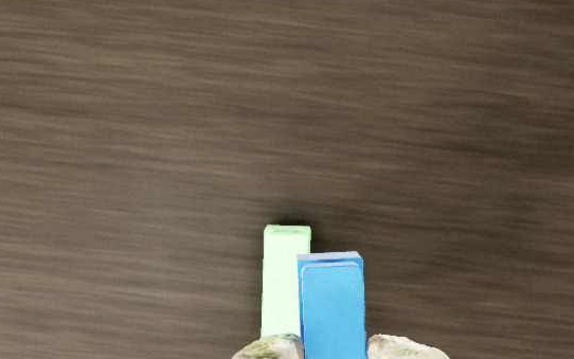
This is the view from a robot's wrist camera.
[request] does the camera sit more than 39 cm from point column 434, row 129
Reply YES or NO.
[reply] NO.
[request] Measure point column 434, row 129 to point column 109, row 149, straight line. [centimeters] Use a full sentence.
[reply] The distance of point column 434, row 129 from point column 109, row 149 is about 14 cm.
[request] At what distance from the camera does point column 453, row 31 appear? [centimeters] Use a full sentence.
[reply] The range from the camera to point column 453, row 31 is 21 cm.
